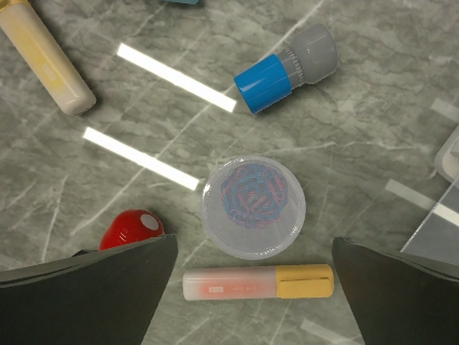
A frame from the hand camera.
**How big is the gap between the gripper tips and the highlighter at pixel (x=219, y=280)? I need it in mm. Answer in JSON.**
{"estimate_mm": 89}

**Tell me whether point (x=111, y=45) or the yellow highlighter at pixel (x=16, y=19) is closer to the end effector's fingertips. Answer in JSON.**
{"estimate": "point (x=111, y=45)"}

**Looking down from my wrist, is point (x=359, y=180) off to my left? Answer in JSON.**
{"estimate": false}

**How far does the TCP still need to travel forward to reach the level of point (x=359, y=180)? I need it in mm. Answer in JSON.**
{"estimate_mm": 67}

